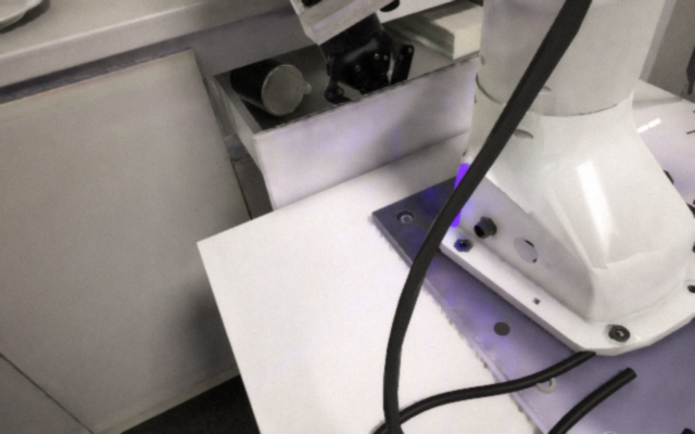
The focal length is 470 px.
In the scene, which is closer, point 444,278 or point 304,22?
point 444,278

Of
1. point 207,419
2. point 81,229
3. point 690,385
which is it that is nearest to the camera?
point 690,385

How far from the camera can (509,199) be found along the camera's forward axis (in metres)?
0.354

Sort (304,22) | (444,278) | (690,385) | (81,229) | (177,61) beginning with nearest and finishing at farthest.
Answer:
1. (690,385)
2. (444,278)
3. (304,22)
4. (177,61)
5. (81,229)

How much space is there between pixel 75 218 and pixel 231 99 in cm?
29.1

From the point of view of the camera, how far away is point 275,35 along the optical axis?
0.685 m

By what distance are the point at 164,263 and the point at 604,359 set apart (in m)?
0.690

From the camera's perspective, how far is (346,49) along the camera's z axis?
21.10 inches

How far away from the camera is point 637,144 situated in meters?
0.341

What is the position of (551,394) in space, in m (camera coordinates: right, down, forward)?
(0.140, 0.122, 0.323)

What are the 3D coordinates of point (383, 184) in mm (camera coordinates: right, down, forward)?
(41, -36, 528)

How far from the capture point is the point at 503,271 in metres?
0.389

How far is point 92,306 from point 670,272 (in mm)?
815

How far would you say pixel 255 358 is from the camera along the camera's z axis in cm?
38.8

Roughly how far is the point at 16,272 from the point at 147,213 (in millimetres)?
202

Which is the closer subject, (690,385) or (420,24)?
(690,385)

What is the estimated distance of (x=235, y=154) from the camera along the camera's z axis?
772mm

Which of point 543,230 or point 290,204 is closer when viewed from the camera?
point 543,230

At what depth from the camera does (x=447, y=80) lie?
52.5 cm

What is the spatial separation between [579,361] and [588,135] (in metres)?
0.159

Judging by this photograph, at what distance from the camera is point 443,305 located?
39.5cm

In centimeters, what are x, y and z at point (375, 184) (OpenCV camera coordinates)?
(3.1, -3.6, 53.0)

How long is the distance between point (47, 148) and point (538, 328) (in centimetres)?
62.4
